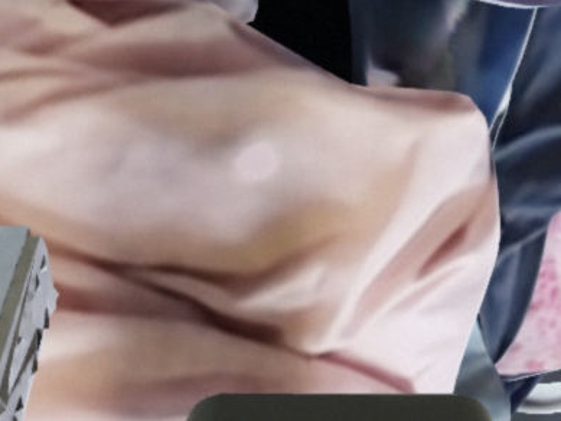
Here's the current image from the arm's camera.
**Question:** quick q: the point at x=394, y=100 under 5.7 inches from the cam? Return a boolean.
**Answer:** False

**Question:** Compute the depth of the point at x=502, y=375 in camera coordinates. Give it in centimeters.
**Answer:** Approximately 59.8 centimeters

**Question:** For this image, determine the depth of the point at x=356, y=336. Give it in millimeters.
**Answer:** Approximately 336 millimeters

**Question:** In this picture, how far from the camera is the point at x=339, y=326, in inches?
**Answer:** Approximately 13.0 inches

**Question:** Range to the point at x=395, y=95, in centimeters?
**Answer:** Approximately 30.7 centimeters

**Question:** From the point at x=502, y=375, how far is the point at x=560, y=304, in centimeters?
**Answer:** Approximately 5.9 centimeters

